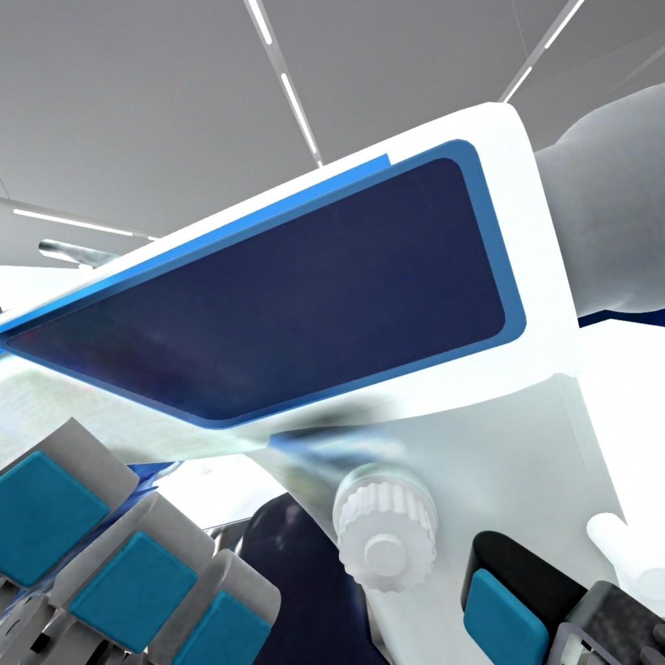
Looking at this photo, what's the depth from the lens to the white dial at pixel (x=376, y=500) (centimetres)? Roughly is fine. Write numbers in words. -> Ten centimetres
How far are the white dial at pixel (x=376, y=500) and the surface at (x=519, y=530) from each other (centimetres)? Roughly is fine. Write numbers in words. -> Six centimetres
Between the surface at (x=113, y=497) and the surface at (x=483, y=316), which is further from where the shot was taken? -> The surface at (x=483, y=316)
